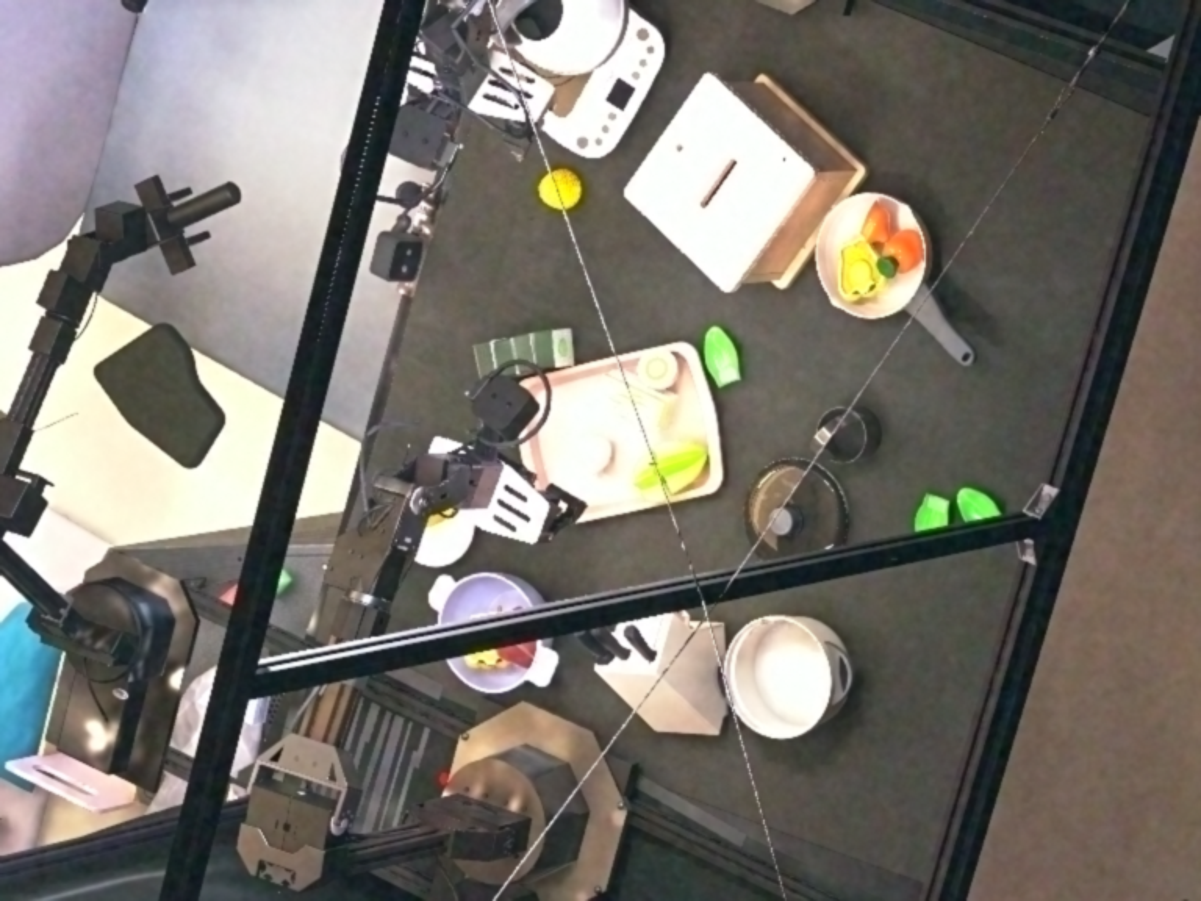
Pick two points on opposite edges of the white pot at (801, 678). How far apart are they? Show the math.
True size: about 11.8 cm
Opposite edges: (759, 617), (814, 727)
Size in the image = sqrt((814 - 759)^2 + (727 - 617)^2) = 123 px
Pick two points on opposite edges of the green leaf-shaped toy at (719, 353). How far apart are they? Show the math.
True size: about 5.5 cm
Opposite edges: (711, 328), (729, 383)
Size in the image = sqrt((729 - 711)^2 + (383 - 328)^2) = 58 px
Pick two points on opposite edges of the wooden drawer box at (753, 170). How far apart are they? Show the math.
True size: about 18.8 cm
Opposite edges: (691, 260), (800, 104)
Size in the image = sqrt((800 - 691)^2 + (260 - 104)^2) = 190 px
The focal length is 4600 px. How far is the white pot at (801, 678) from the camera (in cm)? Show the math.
Depth = focal length * true size / size in the image = 4600 * 11.8 / 123 = 441.3 cm
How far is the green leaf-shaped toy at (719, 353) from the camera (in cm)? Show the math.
Depth = focal length * true size / size in the image = 4600 * 5.5 / 58 = 436.2 cm
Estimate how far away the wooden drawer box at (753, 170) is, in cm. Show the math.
Depth = focal length * true size / size in the image = 4600 * 18.8 / 190 = 455.2 cm
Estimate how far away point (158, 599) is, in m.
4.760
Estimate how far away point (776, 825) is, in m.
4.436
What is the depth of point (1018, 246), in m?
4.251
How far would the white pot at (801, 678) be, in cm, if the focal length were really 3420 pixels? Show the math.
Depth = focal length * true size / size in the image = 3420 * 11.8 / 123 = 328.1 cm
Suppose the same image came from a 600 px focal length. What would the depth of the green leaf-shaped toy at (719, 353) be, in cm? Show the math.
Depth = focal length * true size / size in the image = 600 * 5.5 / 58 = 56.9 cm
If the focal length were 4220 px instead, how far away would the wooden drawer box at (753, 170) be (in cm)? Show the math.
Depth = focal length * true size / size in the image = 4220 * 18.8 / 190 = 417.6 cm
